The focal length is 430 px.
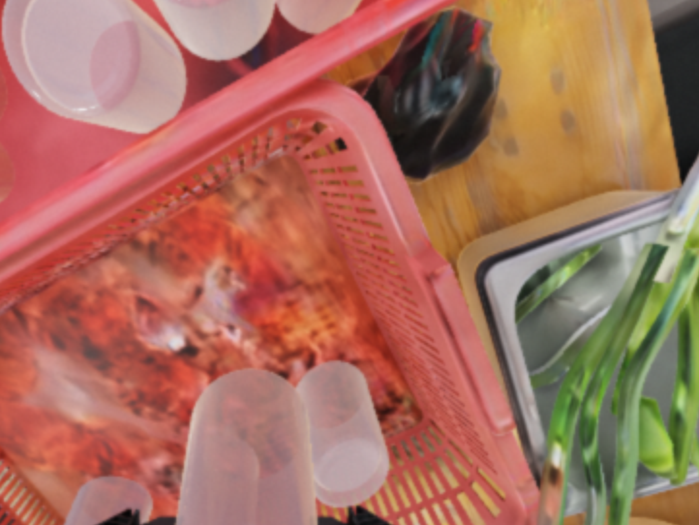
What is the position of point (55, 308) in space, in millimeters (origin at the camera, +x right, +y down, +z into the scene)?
(-221, 35, 280)

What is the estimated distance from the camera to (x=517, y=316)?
345 millimetres

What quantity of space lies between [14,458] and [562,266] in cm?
46.0

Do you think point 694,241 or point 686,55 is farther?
point 686,55

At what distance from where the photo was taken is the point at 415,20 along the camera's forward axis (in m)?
0.185

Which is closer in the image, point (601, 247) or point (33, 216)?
point (33, 216)

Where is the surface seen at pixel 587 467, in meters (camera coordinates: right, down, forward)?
(0.133, 0.122, 0.281)

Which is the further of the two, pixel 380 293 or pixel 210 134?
pixel 380 293

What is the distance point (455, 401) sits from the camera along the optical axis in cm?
27.3

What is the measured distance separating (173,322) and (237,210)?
3.87 inches

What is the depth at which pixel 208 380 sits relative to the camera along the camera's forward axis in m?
0.320

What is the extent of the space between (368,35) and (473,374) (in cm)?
16.0

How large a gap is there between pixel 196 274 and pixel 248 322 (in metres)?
0.054

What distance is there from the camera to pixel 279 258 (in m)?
0.307

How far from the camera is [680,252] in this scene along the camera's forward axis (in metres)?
0.248

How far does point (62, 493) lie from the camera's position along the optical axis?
12.58 inches

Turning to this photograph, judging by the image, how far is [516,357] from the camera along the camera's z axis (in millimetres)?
252
